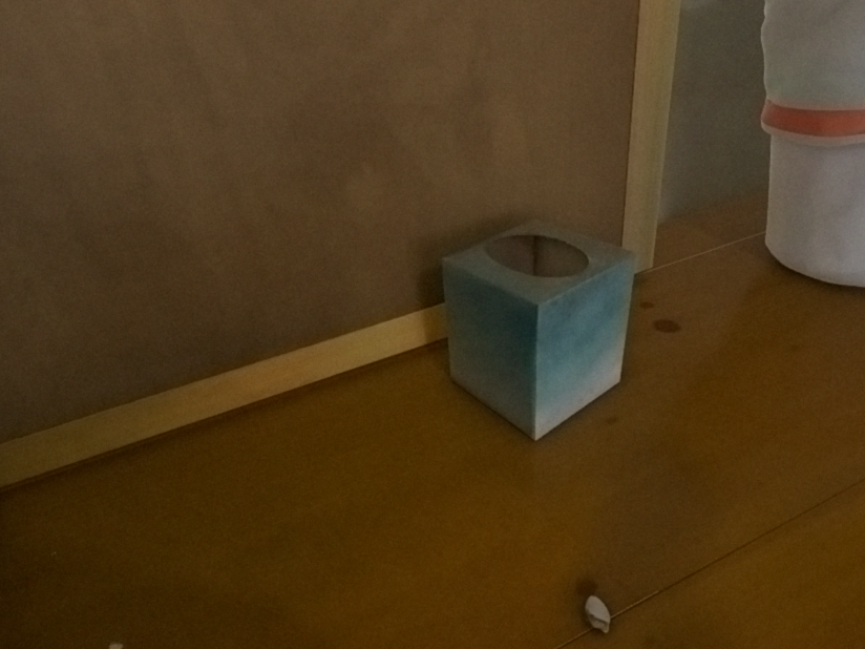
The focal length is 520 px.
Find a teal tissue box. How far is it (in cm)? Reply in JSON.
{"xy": [538, 358], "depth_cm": 38.9}
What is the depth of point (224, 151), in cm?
40.6
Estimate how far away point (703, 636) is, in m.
0.30
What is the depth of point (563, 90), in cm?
49.2
